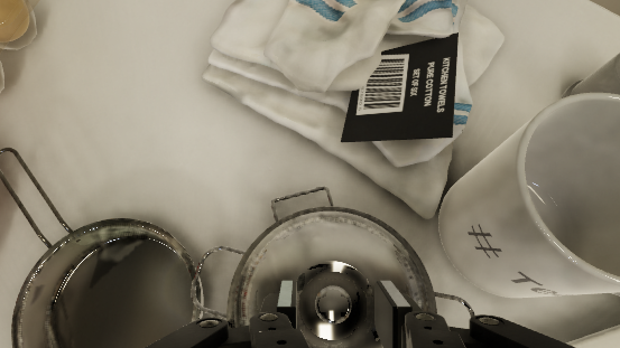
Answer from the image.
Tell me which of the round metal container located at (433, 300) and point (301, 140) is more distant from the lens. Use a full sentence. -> Seen from the camera, of the round metal container located at (433, 300) and point (301, 140) the further one is point (301, 140).
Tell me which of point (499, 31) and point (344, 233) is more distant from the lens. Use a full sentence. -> Seen from the camera, of point (499, 31) and point (344, 233) the further one is point (499, 31).
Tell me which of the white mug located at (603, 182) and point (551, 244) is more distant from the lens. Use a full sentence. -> Seen from the camera, of the white mug located at (603, 182) and point (551, 244) the further one is the white mug located at (603, 182).
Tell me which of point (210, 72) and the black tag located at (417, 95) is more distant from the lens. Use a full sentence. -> Seen from the camera, of point (210, 72) and the black tag located at (417, 95) the further one is point (210, 72).
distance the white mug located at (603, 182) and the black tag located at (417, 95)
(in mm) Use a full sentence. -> The black tag located at (417, 95) lies at a distance from the white mug located at (603, 182) of about 107 mm.
